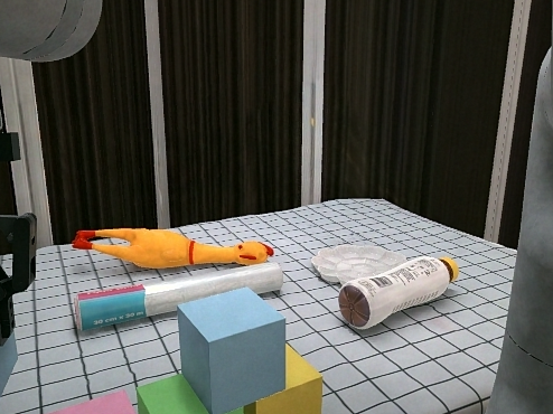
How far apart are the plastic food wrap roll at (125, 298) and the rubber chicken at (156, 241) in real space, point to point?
0.18 m
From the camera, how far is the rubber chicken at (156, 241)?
0.84 m
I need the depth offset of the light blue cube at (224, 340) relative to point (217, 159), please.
-1.07 m
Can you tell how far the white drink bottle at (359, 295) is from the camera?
0.65 m
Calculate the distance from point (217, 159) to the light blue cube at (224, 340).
1.10 m
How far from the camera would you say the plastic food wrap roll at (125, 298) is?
0.66 m
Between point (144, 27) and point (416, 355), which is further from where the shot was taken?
point (144, 27)
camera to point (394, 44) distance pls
1.27 m
